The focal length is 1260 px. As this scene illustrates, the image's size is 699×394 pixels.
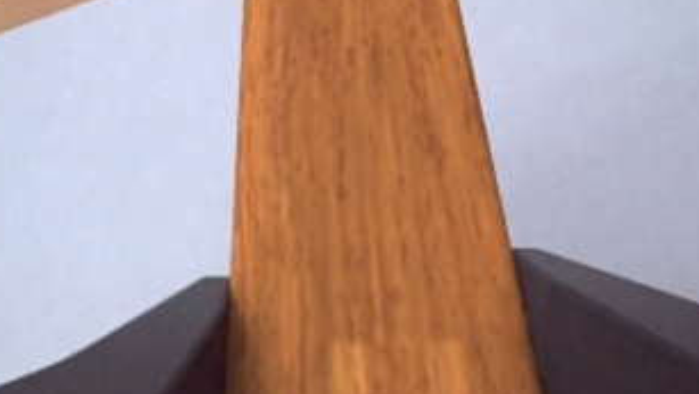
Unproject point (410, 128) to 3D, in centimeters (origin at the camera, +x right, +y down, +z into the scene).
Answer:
(0.5, -0.6, 10.5)

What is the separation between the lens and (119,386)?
0.200 feet

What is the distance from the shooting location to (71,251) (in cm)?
35.9

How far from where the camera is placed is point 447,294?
0.293ft

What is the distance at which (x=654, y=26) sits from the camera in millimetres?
340

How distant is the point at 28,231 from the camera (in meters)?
0.374

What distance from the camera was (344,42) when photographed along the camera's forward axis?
115 millimetres

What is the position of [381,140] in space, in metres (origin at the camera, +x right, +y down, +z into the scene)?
(0.003, -0.005, 0.104)

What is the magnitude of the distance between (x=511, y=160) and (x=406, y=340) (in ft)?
0.781

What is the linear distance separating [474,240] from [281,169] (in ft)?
0.055

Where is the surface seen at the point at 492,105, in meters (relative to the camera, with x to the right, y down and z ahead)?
(0.038, -0.024, 0.339)

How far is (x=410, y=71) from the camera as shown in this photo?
11.2cm

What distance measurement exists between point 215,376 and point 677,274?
210 mm

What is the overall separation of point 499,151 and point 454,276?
9.29 inches

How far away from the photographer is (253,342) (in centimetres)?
8.6

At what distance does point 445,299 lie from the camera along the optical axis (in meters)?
0.089
